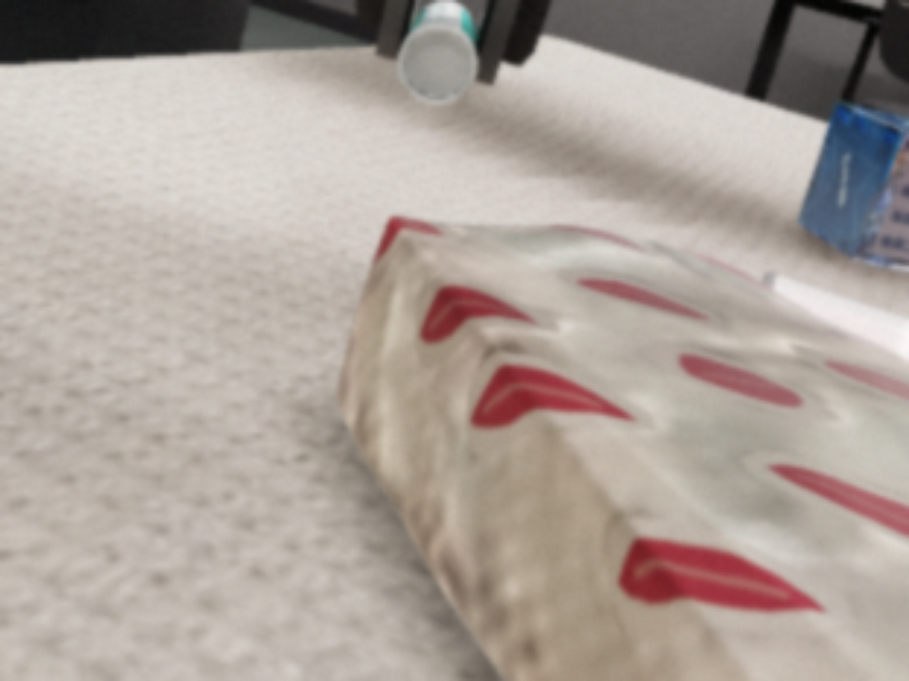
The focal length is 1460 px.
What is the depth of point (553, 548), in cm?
17.8
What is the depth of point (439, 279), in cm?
22.9
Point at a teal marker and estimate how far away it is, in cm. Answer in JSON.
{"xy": [422, 59], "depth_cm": 30.4}
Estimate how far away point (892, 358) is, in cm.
22.5
